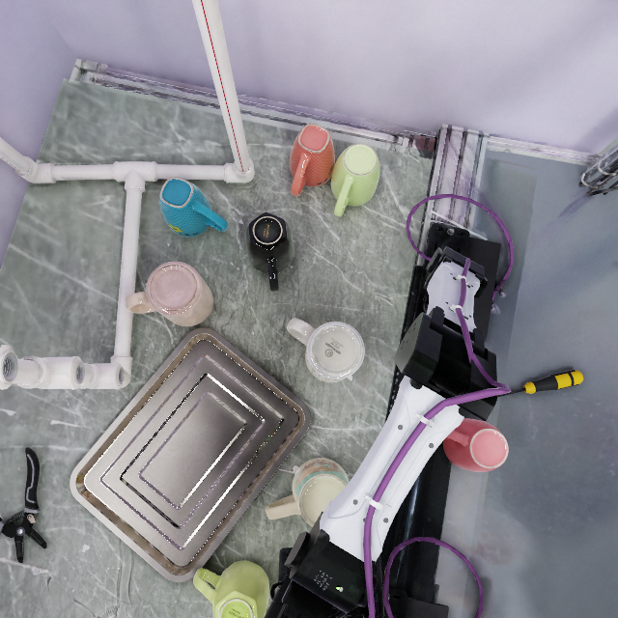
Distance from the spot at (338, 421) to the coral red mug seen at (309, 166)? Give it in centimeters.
43.3cm
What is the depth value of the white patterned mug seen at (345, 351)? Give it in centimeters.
79.1cm
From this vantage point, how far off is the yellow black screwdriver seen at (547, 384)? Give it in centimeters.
88.4cm
